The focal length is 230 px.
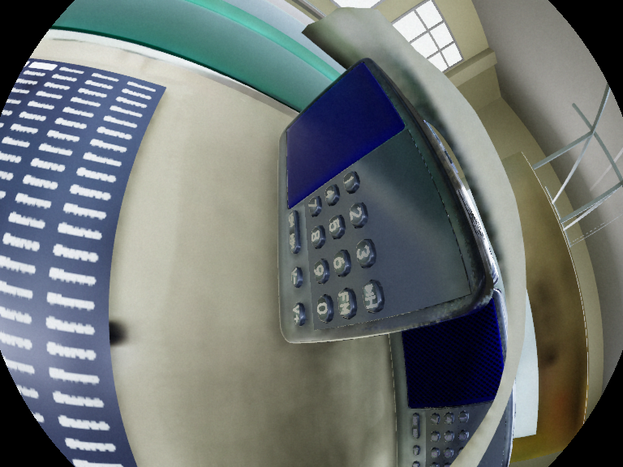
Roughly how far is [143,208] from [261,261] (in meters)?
0.048

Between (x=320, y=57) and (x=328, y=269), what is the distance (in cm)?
38.2

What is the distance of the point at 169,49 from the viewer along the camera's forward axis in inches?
3.54

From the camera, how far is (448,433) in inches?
2.78

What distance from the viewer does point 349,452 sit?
7.2cm

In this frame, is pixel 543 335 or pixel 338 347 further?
pixel 543 335

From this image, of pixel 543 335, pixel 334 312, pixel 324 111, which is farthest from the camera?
pixel 543 335

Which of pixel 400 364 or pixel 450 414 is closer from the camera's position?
pixel 450 414

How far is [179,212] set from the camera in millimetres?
71

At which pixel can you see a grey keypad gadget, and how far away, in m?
(356, 221), 0.061 m

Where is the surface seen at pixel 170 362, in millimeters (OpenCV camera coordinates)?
(-41, 37, 50)

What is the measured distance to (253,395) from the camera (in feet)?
0.203

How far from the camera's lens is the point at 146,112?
6.9cm

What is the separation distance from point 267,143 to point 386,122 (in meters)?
0.075

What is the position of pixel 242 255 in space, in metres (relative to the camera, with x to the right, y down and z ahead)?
(-0.026, 0.008, 0.083)

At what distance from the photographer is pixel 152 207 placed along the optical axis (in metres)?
0.064

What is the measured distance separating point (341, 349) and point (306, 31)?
0.555 ft

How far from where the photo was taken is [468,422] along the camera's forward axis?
67 millimetres
